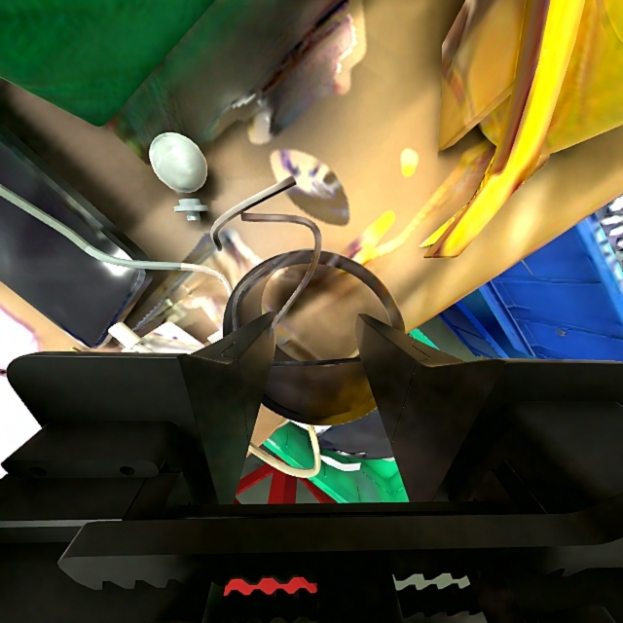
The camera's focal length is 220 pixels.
Input: Estimate how far from the lens the small grey ball @ (179, 172) is. (in centimetres)
Output: 11.1 centimetres
Input: depth of the white cord @ (12, 197)
(in centimetres)
Output: 8.8 centimetres
Input: which of the surface at (198, 203) and the tape roll @ (243, 298) does the camera see from farther away
Output: the surface at (198, 203)
